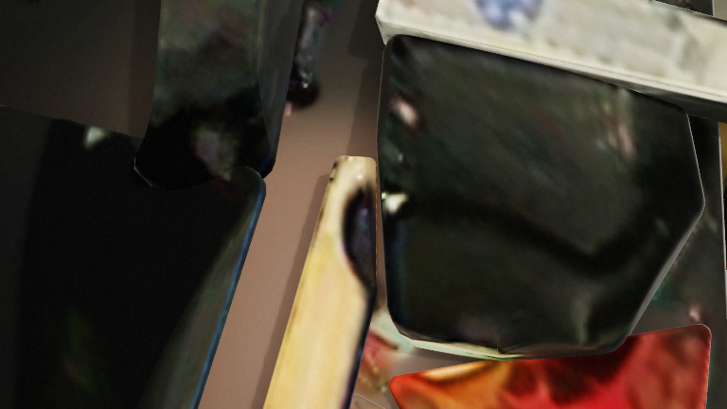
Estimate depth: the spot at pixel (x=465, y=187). About 13.8 in.
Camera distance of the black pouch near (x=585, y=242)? About 13.0 in.
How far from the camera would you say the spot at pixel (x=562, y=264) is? About 13.1 in.
